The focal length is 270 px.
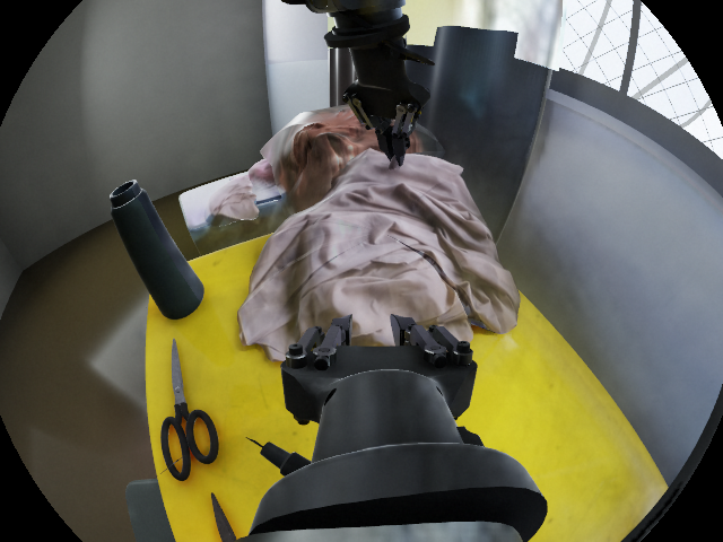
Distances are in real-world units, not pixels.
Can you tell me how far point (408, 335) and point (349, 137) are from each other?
0.394 meters

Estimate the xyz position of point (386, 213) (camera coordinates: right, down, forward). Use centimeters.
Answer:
(3.0, -6.8, 31.3)

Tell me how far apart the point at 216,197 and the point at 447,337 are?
487mm

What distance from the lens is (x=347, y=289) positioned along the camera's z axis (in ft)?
0.872

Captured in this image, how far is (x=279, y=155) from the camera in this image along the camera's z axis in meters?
0.481

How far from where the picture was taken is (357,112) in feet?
0.859

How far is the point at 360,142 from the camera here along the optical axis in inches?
17.29

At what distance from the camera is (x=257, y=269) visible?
0.314 m

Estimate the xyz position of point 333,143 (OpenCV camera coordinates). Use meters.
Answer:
(-0.046, -0.210, 0.407)

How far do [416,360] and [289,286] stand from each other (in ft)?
0.714

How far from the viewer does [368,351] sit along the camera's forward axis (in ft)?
0.435

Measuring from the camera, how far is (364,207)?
317mm

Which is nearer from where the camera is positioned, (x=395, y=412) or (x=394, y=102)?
(x=395, y=412)

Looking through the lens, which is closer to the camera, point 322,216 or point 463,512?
point 463,512

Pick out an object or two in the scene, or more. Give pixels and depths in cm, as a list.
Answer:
- black handled scissors (179,407): 20.5 cm
- small pink fabric scrap (225,198): 43.9 cm
- dark thread cone (154,261): 23.1 cm

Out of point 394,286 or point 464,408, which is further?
point 394,286

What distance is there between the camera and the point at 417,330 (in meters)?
0.145

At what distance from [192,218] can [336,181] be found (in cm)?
31.0
